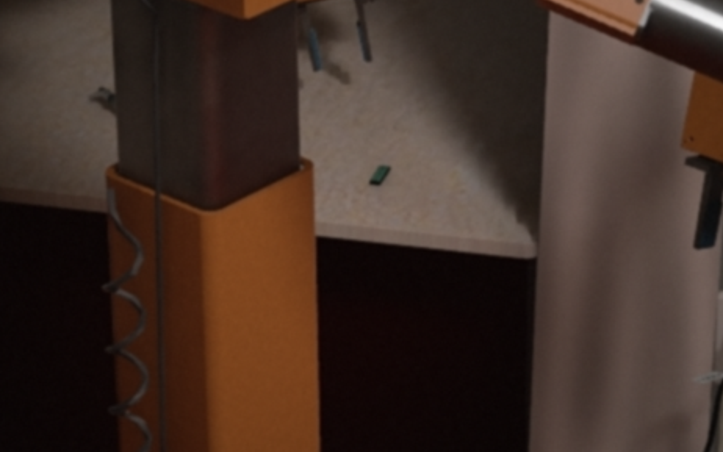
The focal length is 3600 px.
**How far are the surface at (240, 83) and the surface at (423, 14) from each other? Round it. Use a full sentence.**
distance from the surface at (240, 83) to the surface at (423, 14) is roughly 4 feet

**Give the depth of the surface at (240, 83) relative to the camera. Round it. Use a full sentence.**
The surface at (240, 83) lies at roughly 10 feet from the camera.

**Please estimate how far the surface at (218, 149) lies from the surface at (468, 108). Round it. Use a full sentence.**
The distance of the surface at (218, 149) from the surface at (468, 108) is about 3 feet.

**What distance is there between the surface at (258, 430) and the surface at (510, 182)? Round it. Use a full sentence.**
The straight-line distance between the surface at (258, 430) and the surface at (510, 182) is 2 feet.

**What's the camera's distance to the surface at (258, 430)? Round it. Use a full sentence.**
The estimated depth of the surface at (258, 430) from the camera is 11 feet.

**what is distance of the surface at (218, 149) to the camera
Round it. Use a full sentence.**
Along the camera's viewing axis, the surface at (218, 149) is 10 feet out.

